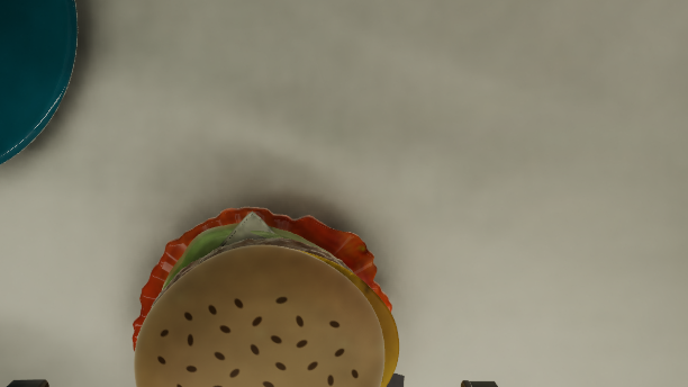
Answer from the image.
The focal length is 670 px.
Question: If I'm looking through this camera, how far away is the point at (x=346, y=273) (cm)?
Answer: 18.2

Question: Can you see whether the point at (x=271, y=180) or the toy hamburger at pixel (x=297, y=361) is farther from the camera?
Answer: point at (x=271, y=180)

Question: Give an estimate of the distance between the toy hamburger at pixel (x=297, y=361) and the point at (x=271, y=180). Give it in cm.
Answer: 7.4

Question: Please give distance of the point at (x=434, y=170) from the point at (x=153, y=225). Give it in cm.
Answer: 9.5

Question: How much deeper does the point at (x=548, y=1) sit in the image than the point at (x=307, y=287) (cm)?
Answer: 4.8

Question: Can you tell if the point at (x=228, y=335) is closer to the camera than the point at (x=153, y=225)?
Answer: yes

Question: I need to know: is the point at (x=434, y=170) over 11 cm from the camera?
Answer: yes

